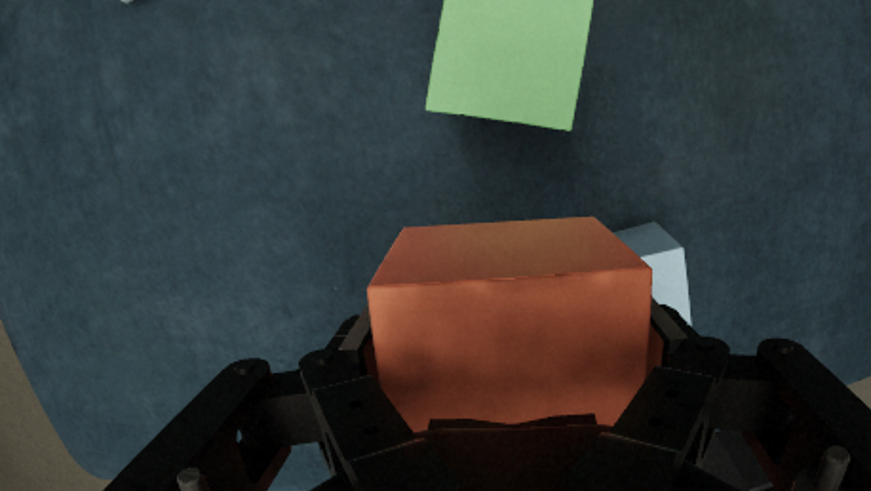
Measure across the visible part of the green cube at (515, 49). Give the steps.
Actual size ≈ 6.8 cm
Edges: (437, 36), (583, 61)
Size in pixels = √((583 − 437)² + (61 − 36)²) = 148 px
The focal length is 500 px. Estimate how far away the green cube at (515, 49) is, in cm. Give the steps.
Depth = focal length × actual size / size in pixels = 500 × 6.8 / 148 = 23.0 cm
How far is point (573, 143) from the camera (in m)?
0.367
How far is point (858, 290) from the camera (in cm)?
40.2
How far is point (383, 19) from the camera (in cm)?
34.2
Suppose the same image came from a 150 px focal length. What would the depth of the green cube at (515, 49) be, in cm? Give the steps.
Depth = focal length × actual size / size in pixels = 150 × 6.8 / 148 = 6.9 cm
